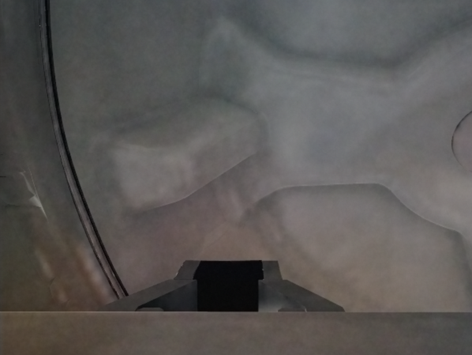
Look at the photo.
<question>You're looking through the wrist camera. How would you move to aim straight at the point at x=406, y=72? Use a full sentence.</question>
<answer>To face the point at x=406, y=72 head-on, the hand should translate 0.060 meters right and 0.069 meters up.</answer>
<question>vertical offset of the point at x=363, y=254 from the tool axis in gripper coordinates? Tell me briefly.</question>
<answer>The gripper should go 0.011 meters down.</answer>
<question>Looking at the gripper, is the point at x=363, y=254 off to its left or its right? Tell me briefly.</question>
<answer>Measured against the claw, the point at x=363, y=254 lies right.</answer>
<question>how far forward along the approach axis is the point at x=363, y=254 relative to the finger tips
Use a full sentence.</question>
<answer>Ignoring sideways offset, the point at x=363, y=254 is ahead of the fingertips along the approach axis by 0.058 meters.</answer>
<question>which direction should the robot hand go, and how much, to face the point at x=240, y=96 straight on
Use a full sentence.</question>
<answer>Pointing the fingers straight at the point at x=240, y=96 calls for a shift of 0.001 meters right and 0.064 meters up.</answer>
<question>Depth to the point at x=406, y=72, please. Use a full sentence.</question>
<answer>The image puts the point at x=406, y=72 at a depth of 0.110 meters.</answer>
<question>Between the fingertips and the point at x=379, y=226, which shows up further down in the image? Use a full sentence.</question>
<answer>In the image, the fingertips appear further down.</answer>
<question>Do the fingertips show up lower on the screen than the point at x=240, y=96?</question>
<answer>Yes.</answer>
